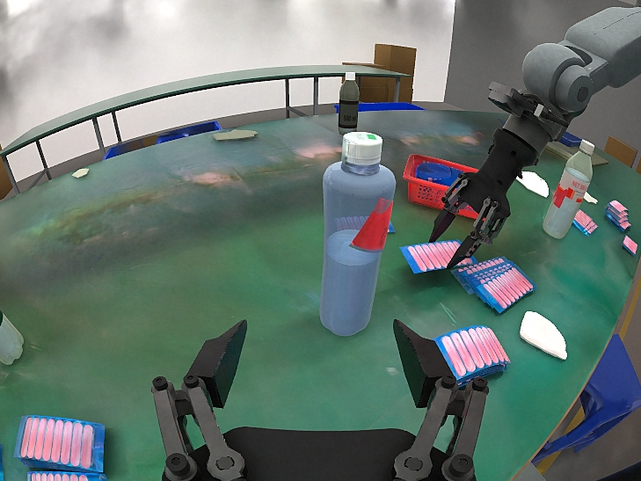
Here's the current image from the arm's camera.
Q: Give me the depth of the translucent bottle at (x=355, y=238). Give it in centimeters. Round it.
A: Approximately 25 cm.
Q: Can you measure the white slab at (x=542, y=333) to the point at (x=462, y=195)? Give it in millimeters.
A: Just about 234 mm.
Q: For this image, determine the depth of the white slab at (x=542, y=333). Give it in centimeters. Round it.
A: Depth: 32 cm.
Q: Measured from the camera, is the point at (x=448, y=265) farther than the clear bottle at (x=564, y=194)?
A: No.
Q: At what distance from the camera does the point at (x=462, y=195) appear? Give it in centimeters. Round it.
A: 38 cm from the camera.
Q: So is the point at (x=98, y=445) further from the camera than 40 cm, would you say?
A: No.
